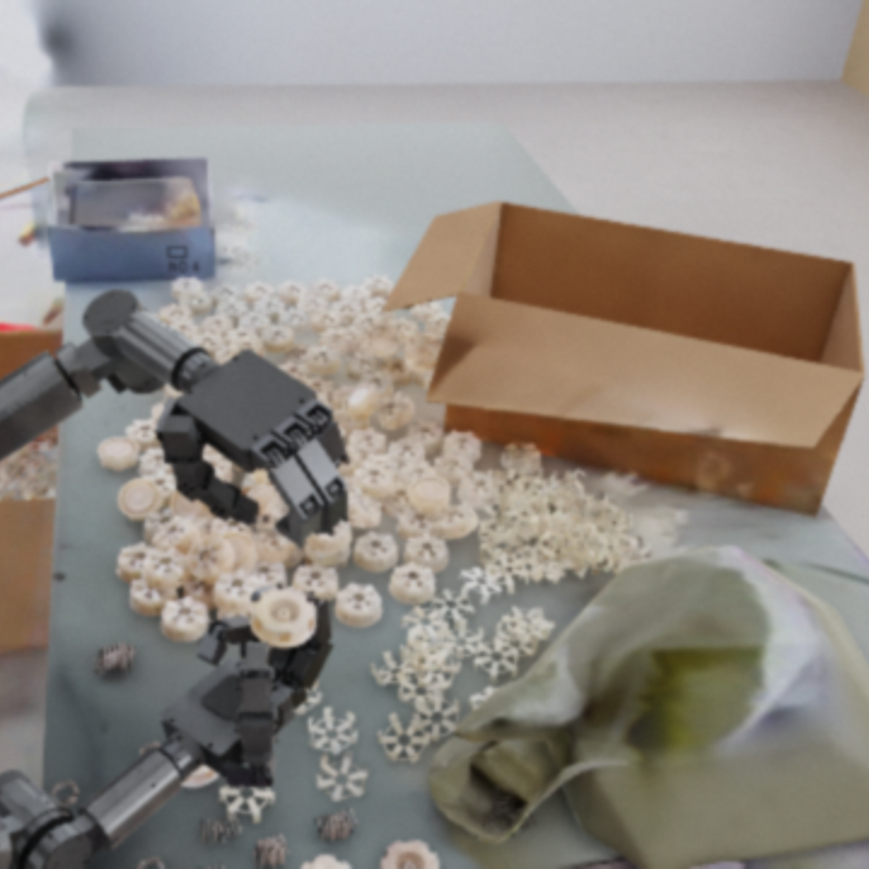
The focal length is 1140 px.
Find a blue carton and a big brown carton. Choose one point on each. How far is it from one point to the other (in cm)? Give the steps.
Blue carton: pixel (170, 232), depth ≈ 228.3 cm
Big brown carton: pixel (619, 339), depth ≈ 169.0 cm
Difference across the image ≈ 81.4 cm
Depth difference = 228.3 - 169.0 = 59.3 cm
Straight-line distance = √(difference across the image² + depth difference²) = √(81.4² + 59.3²) = 100.7 cm
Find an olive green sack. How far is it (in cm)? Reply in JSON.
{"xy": [722, 725], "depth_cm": 128.0}
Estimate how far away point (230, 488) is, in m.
1.113
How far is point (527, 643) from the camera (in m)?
1.518
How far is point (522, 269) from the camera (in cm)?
216.0
